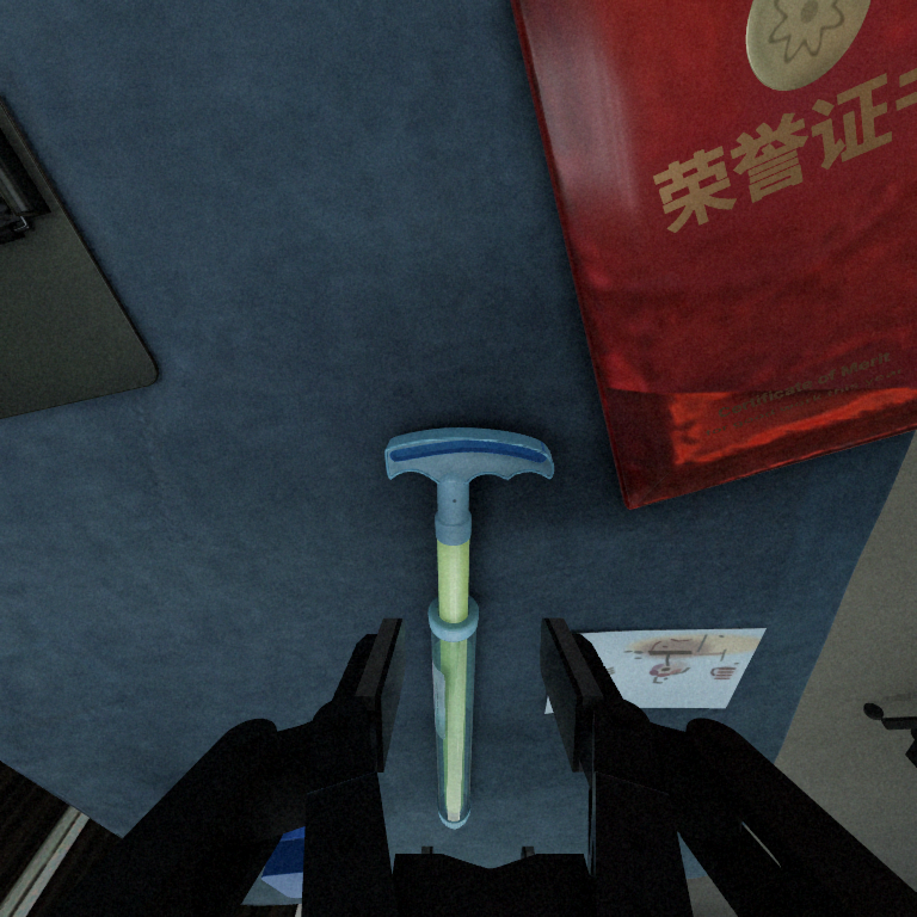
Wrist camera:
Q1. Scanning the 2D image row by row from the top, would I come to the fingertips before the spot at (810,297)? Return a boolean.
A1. false

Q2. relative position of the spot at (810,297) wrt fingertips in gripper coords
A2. 13.2 cm right, 12.3 cm up and 3.8 cm forward

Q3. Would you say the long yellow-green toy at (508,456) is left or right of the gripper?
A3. right

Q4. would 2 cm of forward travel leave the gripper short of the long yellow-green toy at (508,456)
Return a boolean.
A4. true

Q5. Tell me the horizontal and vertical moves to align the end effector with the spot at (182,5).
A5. 9.1 cm left and 20.5 cm up

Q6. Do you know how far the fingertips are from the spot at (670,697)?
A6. roughly 25.9 cm

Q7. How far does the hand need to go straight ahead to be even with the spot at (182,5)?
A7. roughly 2.2 cm

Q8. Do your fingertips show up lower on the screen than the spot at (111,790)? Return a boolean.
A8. false

